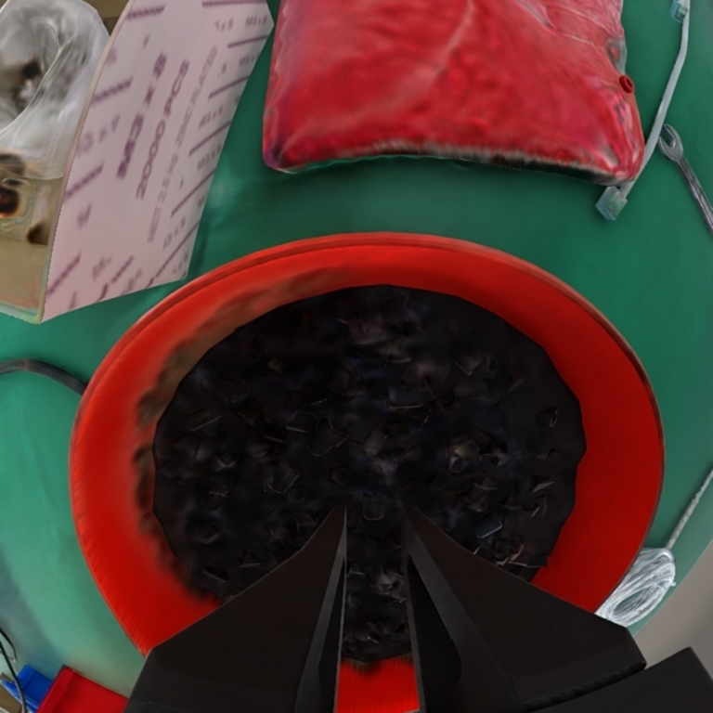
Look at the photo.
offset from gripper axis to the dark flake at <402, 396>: Right by 0.7 cm / up by 3.8 cm.
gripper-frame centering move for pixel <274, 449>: Left by 3.0 cm / up by 2.0 cm.
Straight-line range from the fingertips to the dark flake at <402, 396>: 3.9 cm.
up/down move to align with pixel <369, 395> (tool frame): Up by 3.7 cm.
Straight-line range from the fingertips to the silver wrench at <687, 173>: 22.3 cm.
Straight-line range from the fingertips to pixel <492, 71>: 14.3 cm.
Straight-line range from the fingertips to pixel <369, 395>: 3.9 cm.
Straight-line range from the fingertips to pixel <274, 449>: 3.7 cm.
